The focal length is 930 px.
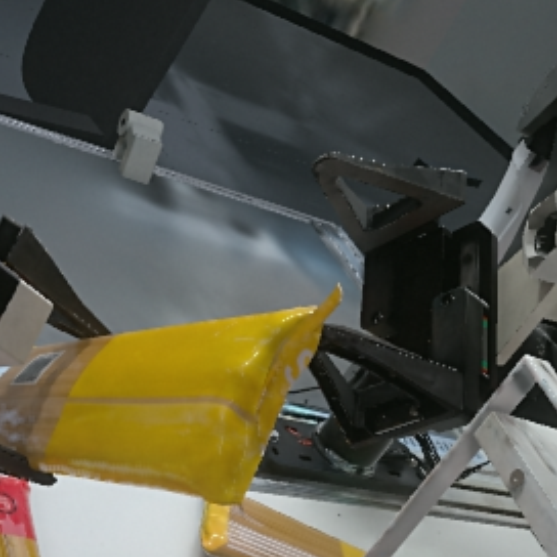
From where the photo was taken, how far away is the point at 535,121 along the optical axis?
2.418 ft

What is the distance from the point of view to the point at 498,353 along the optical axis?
0.467 m

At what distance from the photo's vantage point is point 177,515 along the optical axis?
742 millimetres

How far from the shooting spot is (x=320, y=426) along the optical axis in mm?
916

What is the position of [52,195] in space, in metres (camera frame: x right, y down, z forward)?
(-0.277, -0.100, 1.143)

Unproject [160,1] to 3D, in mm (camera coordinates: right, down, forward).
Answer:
(-219, -496, 1770)

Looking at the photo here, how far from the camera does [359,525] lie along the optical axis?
86.2 centimetres

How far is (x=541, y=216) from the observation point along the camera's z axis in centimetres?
44.6

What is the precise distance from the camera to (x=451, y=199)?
0.492m

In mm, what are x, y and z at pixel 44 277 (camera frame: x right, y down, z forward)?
(-113, -1, 444)

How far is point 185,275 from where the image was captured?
1139mm

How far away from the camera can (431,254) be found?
50.7cm
